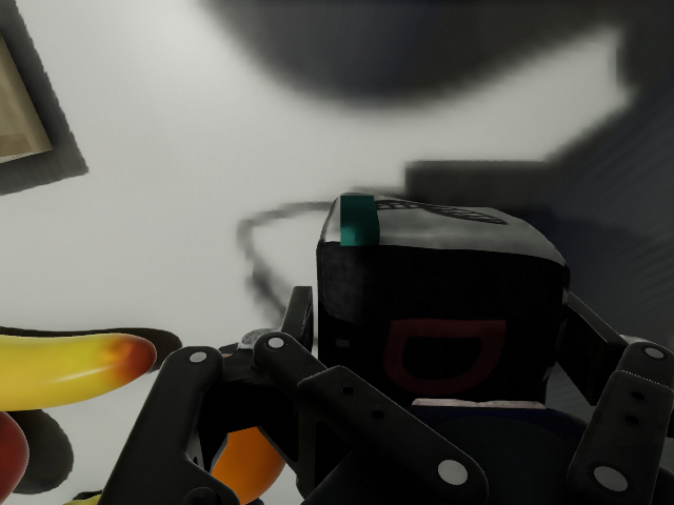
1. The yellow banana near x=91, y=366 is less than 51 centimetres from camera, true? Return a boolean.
True
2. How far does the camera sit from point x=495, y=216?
About 17.1 centimetres from the camera.
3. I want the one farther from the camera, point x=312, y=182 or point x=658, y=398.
Point x=312, y=182 is the farther one.
